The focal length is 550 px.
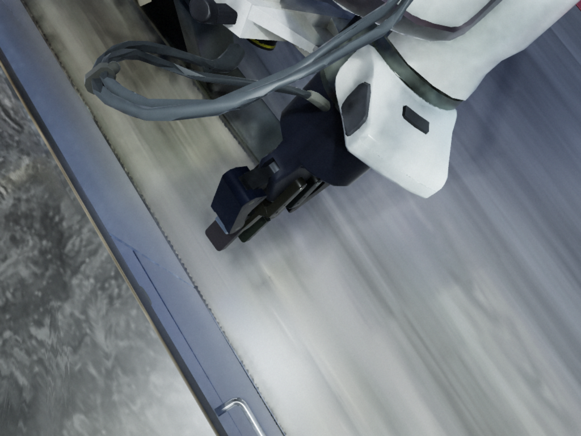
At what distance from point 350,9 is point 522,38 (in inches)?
4.02

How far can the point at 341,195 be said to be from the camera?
1.296 meters

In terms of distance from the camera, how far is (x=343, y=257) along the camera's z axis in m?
1.264

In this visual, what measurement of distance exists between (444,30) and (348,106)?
70 mm

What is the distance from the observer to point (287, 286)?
124.2 centimetres

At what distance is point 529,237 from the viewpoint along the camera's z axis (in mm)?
1300

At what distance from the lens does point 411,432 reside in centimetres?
118.7

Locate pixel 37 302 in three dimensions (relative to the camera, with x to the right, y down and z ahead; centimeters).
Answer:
(-17.3, 5.8, 37.3)

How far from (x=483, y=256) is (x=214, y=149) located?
26.92 inches

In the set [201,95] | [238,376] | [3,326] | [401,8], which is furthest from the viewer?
[201,95]

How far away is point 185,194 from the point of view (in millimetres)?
1276

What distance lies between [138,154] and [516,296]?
0.945m

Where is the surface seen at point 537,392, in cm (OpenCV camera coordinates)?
(55.2, 38.9, 122.1)

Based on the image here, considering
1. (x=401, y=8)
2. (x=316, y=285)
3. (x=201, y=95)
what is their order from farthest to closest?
1. (x=201, y=95)
2. (x=316, y=285)
3. (x=401, y=8)

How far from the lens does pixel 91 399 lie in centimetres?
36.1

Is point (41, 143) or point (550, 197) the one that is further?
point (550, 197)

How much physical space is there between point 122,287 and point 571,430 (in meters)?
1.186

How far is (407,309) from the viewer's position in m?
1.245

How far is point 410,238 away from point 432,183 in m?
0.995

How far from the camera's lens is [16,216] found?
15.17 inches

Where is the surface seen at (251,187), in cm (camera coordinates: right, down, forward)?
(-2.7, -2.1, 37.2)

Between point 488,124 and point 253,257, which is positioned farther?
point 488,124

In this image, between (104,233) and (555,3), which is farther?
(104,233)
